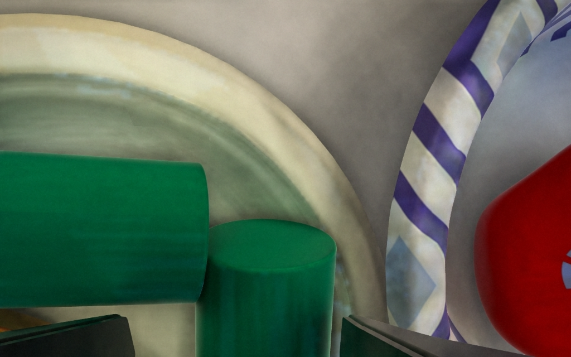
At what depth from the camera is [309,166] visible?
0.365ft

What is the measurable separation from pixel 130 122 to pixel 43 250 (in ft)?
0.112

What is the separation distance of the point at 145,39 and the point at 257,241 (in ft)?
0.150

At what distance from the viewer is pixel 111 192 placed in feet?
0.296

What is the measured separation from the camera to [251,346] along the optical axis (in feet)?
0.312

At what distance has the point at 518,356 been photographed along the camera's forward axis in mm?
46

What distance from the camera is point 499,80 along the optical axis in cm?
9.9

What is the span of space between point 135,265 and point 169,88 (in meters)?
0.035

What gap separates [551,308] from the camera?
11.2cm

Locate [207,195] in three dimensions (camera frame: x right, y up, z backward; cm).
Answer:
(-1.5, -0.3, -9.6)

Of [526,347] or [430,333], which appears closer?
[430,333]

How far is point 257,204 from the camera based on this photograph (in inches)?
4.69

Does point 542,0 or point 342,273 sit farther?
point 342,273

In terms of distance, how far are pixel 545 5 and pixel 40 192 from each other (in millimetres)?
99

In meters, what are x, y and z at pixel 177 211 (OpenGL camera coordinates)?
(-0.020, -0.006, -0.093)

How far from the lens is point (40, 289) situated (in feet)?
0.287

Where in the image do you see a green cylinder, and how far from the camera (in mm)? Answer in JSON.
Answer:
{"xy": [110, 242], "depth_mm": 88}

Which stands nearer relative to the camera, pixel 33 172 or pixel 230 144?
pixel 33 172
